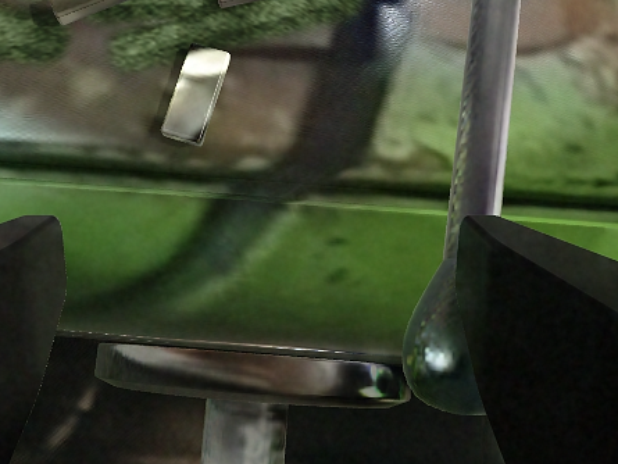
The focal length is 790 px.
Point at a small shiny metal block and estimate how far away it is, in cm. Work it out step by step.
Position in the image: (203, 86)
Edges: (180, 140), (211, 47)
Apparent size = sqrt((211 - 180)**2 + (140 - 47)**2) = 98 px
Actual size ~ 3.3 cm
Distance = focal length * actual size / apparent size = 790 * 3.3 / 98 = 26.6 cm
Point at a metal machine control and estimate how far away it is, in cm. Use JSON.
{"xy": [234, 456], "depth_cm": 37.9}
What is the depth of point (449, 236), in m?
0.218
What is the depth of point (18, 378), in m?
0.081
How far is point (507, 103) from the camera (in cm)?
22.8
